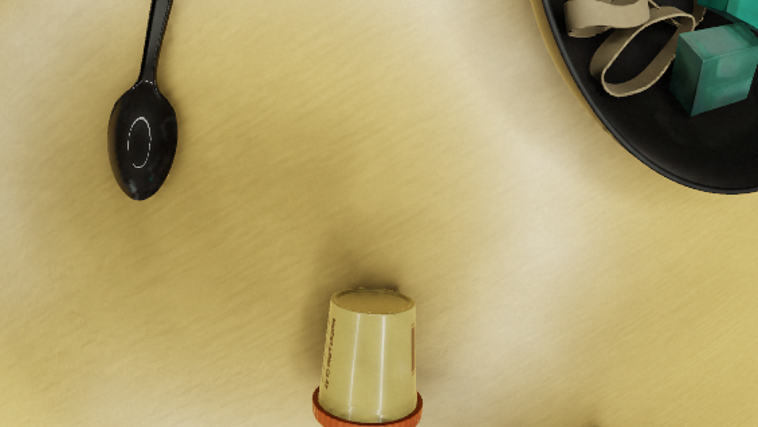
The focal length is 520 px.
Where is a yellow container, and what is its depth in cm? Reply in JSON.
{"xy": [356, 336], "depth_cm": 20.5}
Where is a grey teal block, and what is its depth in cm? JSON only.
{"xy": [707, 73], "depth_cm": 17.3}
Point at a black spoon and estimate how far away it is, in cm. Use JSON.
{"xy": [146, 124], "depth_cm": 20.7}
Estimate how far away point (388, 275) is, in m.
0.24
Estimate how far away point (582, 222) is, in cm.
23.3
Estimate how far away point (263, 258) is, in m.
0.23
